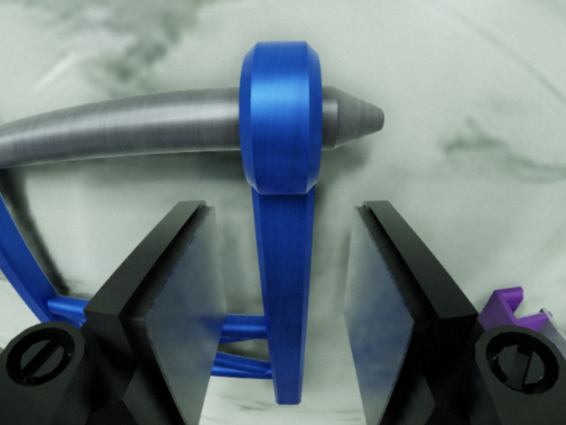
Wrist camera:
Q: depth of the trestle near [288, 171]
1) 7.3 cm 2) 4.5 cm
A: 2
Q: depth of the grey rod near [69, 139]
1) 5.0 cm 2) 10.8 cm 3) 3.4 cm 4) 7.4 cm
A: 1
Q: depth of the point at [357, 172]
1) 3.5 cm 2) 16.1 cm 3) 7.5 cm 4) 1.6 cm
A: 3
